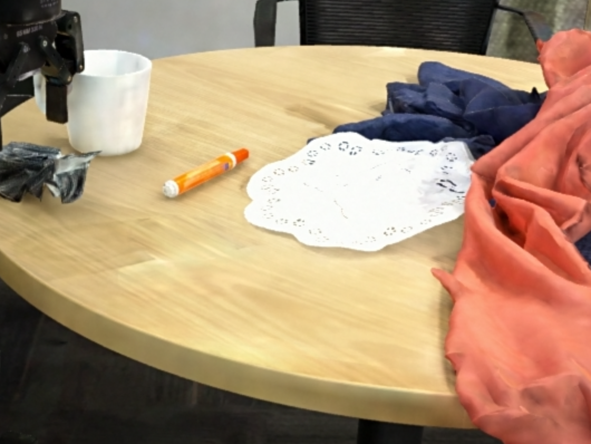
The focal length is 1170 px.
Question: For the spot at <524, 146> and the spot at <223, 435>, which is farther from the camera?
A) the spot at <223, 435>
B) the spot at <524, 146>
Answer: A) the spot at <223, 435>

Question: For the spot at <67, 421> and the white paper doily at <366, 205>, which is farther from the camera?
A) the spot at <67, 421>
B) the white paper doily at <366, 205>
Answer: A) the spot at <67, 421>

Question: For the spot at <257, 19> and the orange marker at <197, 174>, which is farther from the camera?
A) the orange marker at <197, 174>
B) the spot at <257, 19>
Answer: B) the spot at <257, 19>

Question: Would you say the spot at <161, 344> sits under 380 millimeters away from the camera?
A) Yes
B) No
Answer: B) No

Question: i need the depth for the spot at <296, 402>
A) 529 millimeters
B) 828 millimeters
Answer: B) 828 millimeters

